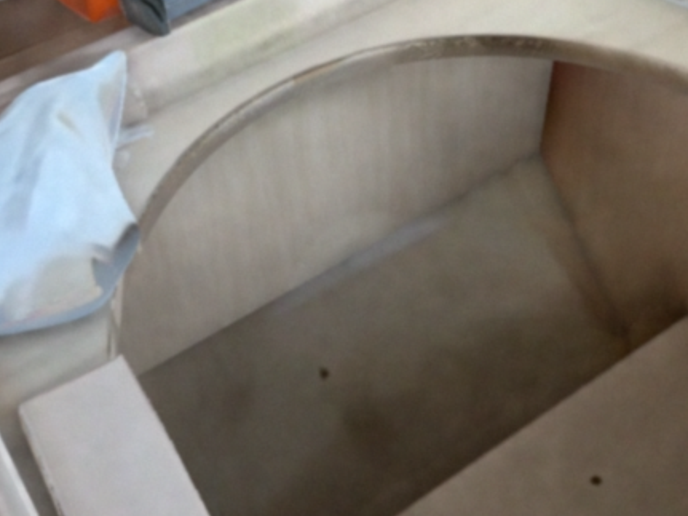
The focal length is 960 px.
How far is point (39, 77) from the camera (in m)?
0.564
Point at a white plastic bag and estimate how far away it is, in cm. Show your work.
Location: (10, 187)
Endpoints: (25, 91), (44, 327)
Size in the image = sqrt((44 - 25)^2 + (327 - 91)^2) = 237 px
Physical size ≈ 13.3 cm
Distance = focal length * physical size / size in the image = 960 * 13.3 / 237 = 53.9 cm
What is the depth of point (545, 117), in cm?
88.1
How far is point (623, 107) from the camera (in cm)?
78.4
